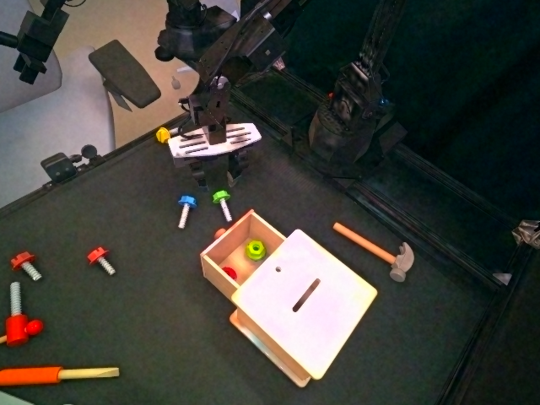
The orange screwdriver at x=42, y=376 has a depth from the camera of 0.426 m.
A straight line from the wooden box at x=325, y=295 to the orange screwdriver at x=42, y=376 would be 0.395 m long.
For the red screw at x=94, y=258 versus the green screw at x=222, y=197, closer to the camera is the red screw.
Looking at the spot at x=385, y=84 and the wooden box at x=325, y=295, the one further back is the spot at x=385, y=84.
